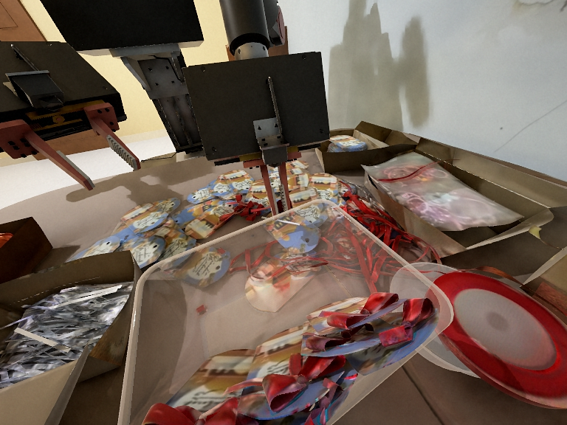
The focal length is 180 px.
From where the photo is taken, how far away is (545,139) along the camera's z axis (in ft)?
1.07

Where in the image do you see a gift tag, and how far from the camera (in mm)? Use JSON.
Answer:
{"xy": [276, 388], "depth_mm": 85}

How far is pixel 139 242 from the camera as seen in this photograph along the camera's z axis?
0.928ft

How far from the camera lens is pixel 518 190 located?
0.961 ft

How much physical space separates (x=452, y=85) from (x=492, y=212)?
39.8cm

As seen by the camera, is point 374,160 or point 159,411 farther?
point 374,160

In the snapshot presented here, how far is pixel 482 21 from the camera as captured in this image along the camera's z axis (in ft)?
1.18

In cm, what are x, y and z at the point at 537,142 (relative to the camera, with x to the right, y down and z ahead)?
(46.5, -12.9, 33.6)

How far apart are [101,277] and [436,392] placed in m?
0.36

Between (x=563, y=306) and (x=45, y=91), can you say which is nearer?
(x=563, y=306)

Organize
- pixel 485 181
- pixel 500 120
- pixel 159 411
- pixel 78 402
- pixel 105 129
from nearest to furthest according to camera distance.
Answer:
pixel 159 411, pixel 78 402, pixel 105 129, pixel 485 181, pixel 500 120

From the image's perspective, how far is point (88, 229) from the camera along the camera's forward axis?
0.34 meters

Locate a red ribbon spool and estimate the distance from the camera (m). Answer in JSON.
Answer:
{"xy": [486, 330], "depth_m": 0.132}

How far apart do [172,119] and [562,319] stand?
105.3 centimetres

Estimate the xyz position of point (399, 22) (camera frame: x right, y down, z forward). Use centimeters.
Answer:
(32.1, -52.4, 50.5)

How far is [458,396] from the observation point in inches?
5.39

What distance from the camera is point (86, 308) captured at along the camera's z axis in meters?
0.20

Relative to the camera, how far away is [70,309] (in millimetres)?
203

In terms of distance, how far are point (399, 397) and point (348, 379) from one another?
9.6 cm
